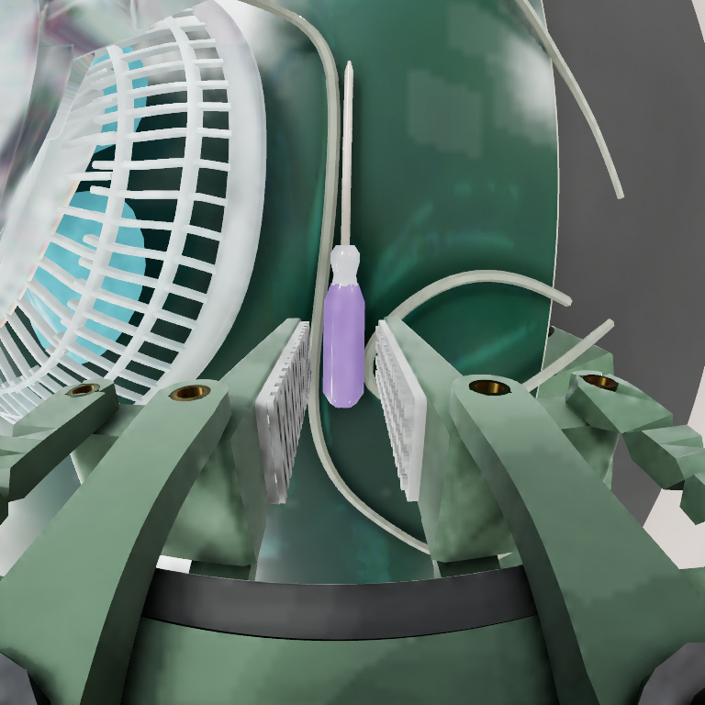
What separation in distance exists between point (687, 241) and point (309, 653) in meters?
1.455

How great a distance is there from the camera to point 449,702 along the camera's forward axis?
1.4cm

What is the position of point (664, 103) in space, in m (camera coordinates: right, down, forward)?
(1.041, -0.833, 0.701)

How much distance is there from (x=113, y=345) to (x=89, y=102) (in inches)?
3.12

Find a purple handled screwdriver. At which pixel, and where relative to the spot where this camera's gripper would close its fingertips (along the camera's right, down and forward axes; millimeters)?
(342, 341), offset (0, -4, 10)

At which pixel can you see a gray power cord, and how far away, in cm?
(331, 179), 12.6 cm

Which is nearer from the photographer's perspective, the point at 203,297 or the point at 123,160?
the point at 123,160

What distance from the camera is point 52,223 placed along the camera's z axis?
78 mm

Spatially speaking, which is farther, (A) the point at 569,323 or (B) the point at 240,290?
(A) the point at 569,323

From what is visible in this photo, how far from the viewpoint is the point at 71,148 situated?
72mm

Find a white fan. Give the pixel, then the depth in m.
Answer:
[50, 106], 0.048 m

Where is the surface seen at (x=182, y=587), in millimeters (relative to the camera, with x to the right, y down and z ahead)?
(-13, 18, 22)

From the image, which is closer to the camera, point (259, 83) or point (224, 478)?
point (224, 478)

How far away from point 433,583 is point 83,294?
4.48 inches

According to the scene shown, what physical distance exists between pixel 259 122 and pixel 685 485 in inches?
5.29

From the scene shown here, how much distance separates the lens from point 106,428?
0.148ft

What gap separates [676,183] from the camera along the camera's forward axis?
2.564 feet

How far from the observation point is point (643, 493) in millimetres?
1120

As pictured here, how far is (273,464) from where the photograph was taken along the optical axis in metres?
0.061

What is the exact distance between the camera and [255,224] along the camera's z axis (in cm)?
11.2
